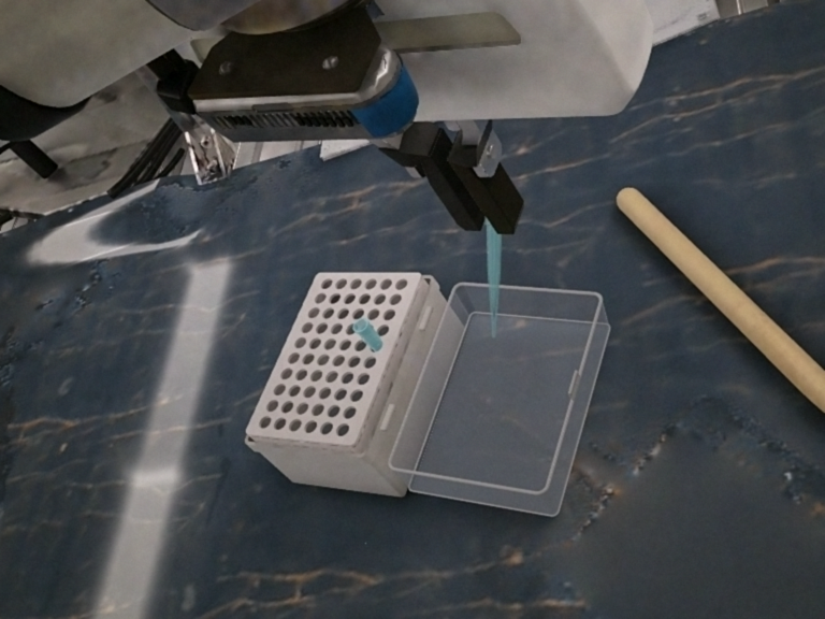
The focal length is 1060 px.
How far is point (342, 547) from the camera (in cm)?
58.4
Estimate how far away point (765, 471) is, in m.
0.50
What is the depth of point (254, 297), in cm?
74.4
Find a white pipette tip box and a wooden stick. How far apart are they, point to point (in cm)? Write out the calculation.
White pipette tip box: at (348, 417), depth ≈ 63.6 cm
Wooden stick: at (769, 331), depth ≈ 52.7 cm
Difference across the image ≈ 22.3 cm
Depth difference = 63.6 - 52.7 = 10.9 cm
Total distance = √(difference across the image² + depth difference²) = √(22.3² + 10.9²) = 24.8 cm
